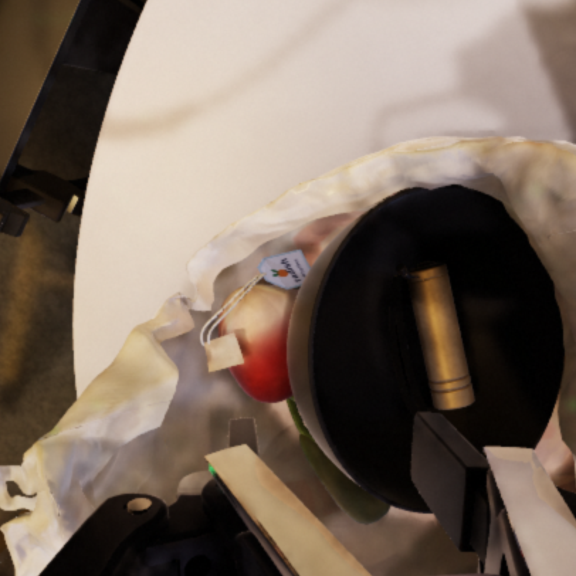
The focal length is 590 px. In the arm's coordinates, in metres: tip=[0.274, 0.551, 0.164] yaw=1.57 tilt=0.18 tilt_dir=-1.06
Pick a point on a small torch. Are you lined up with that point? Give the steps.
Small torch: at (429, 294)
Spot straight below the gripper: (323, 286)
Offset right in the picture ~ 0.061 m
Offset up in the picture ~ -0.007 m
Picture right, in the arm's axes = (cos(yaw), sin(yaw)) = (cos(1.57), sin(1.57)) = (0.001, 1.000)
Picture up, in the arm's axes = (-sin(yaw), cos(yaw)) = (-1.000, 0.001)
Move = offset right * picture right + offset up * picture up = 0.061 * (0.001, 1.000) + (-0.007) * (-1.000, 0.001) = (0.007, 0.061) m
Target = tip + move = (0.274, 0.551) + (0.007, 0.061) = (0.281, 0.612) m
Distance to move = sqrt(0.007**2 + 0.061**2) = 0.061 m
Lined up (within 0.02 m)? 0.061 >= 0.02, so no
